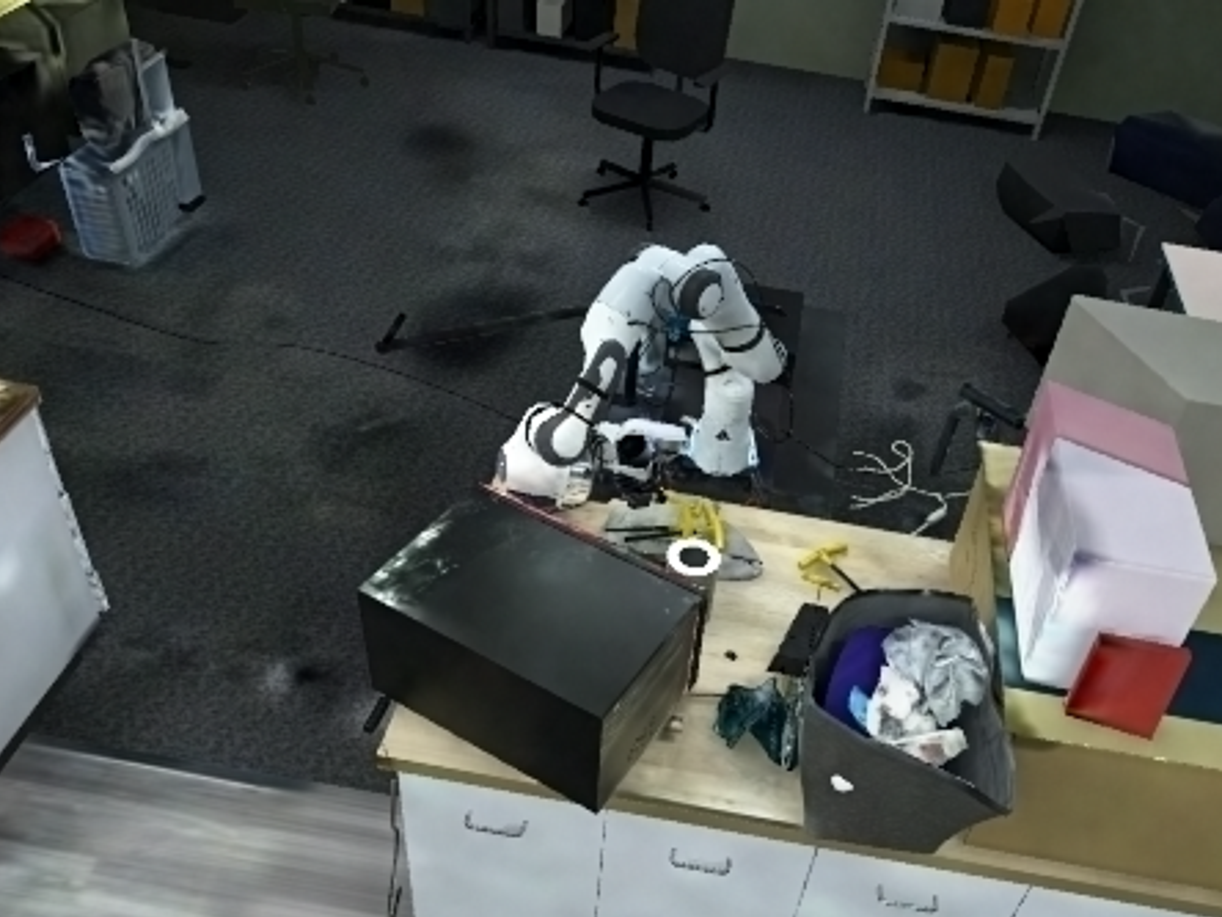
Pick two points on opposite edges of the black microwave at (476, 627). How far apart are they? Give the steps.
True size: about 58.9 cm
Edge pixels: (358, 588), (684, 696)
Size in pixels = sqrt((684 - 358)^2 + (696 - 588)^2) = 343 px
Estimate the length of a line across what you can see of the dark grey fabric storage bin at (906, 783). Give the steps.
True size: about 43.7 cm
Edge pixels: (898, 589), (898, 850)
Size in pixels = 850 - 589 = 261 px
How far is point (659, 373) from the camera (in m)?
3.060
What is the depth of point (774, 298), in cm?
319.6
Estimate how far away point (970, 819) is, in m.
1.718
